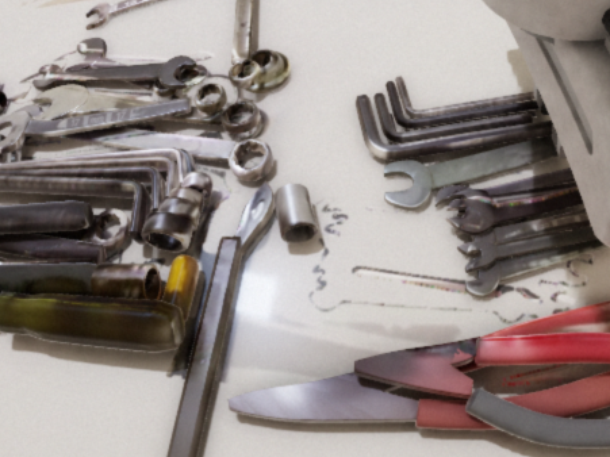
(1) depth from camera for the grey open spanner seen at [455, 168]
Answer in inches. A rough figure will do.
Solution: 12 inches, roughly.
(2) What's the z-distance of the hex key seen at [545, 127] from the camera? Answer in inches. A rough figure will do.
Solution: 12 inches from the camera.
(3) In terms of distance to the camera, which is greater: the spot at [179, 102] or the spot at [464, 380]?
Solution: Farther: the spot at [179, 102]
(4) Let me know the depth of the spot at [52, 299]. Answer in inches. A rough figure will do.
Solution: Approximately 11 inches.
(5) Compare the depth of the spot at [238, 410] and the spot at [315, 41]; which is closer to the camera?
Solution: The spot at [238, 410] sits closer.
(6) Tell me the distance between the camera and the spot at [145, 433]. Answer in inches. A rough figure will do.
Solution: Around 10 inches.
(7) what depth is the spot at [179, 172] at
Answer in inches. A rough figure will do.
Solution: Somewhere near 12 inches.
